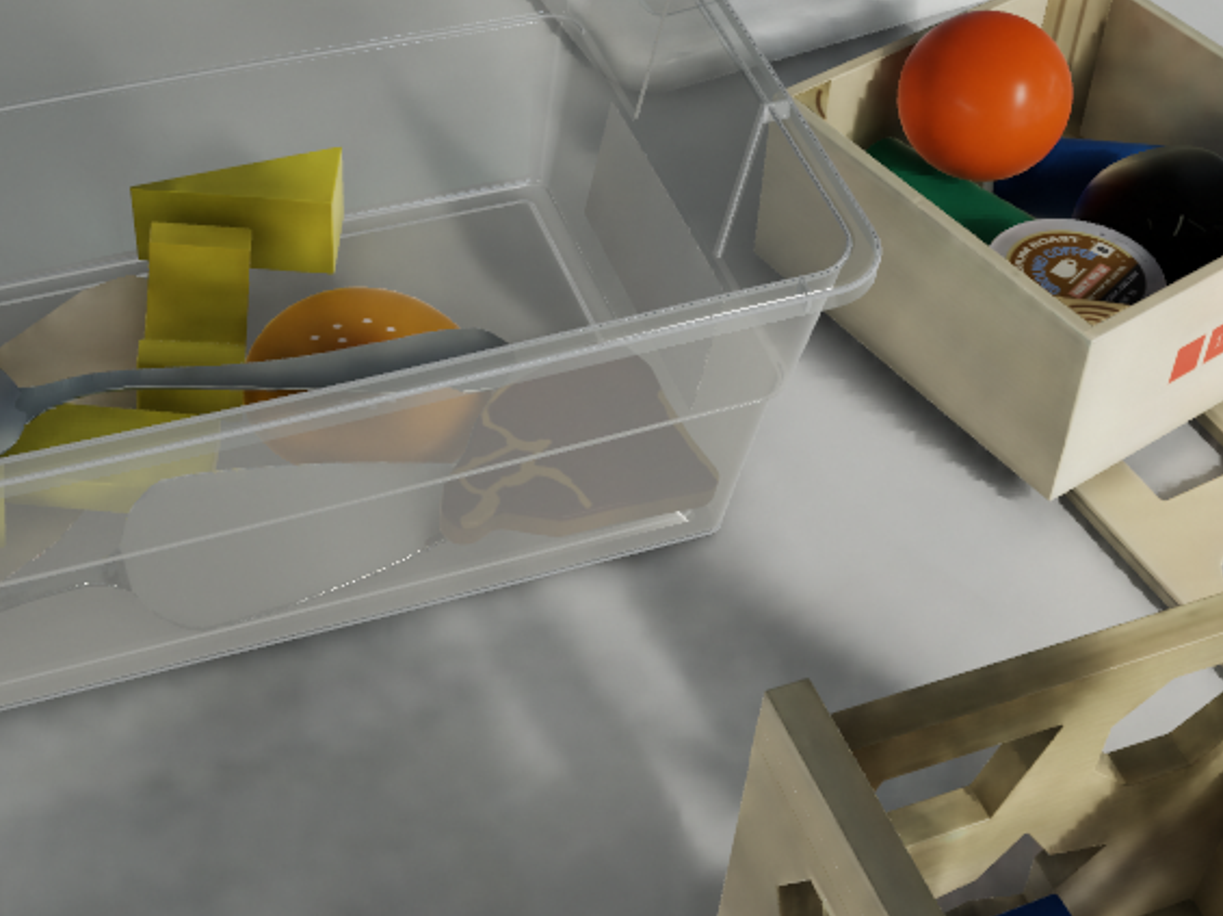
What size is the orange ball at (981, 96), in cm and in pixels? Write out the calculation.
Actual size ≈ 5.1 cm
Endpoints: (898, 96), (1070, 96)
Size in pixels = 1070 - 898 = 172 px
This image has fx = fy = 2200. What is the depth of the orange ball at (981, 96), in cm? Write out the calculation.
Depth = focal length × actual size / size in pixels = 2200 × 5.1 / 172 = 65.2 cm
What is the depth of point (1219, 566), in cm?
61.1
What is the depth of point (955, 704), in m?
0.425
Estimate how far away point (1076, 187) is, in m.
0.684
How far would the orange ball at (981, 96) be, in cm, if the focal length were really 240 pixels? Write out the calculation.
Depth = focal length × actual size / size in pixels = 240 × 5.1 / 172 = 7.1 cm
